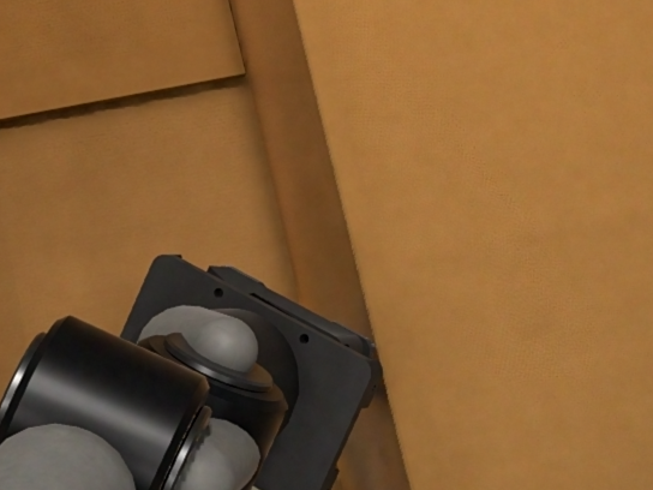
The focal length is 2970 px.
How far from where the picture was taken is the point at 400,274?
3.950 ft

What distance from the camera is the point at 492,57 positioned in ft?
4.05

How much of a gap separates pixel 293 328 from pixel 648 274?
154 mm

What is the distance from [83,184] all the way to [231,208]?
2.96 inches

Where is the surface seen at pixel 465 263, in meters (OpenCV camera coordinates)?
(0.056, 0.008, 1.204)

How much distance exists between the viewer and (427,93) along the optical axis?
1.23 meters

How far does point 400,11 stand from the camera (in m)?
1.25

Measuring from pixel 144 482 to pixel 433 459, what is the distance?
231 mm

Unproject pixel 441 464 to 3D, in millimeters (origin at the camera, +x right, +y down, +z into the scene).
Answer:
(45, 87, 1175)

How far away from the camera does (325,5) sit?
1.25m

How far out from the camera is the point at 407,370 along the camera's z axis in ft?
3.90

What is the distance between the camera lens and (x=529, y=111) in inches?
48.28

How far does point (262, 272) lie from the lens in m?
1.47

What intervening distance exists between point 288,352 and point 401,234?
0.312 feet

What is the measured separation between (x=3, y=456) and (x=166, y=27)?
0.59 metres

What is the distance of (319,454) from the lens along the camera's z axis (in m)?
1.14

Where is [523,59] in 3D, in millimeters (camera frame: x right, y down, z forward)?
(82, -77, 1235)
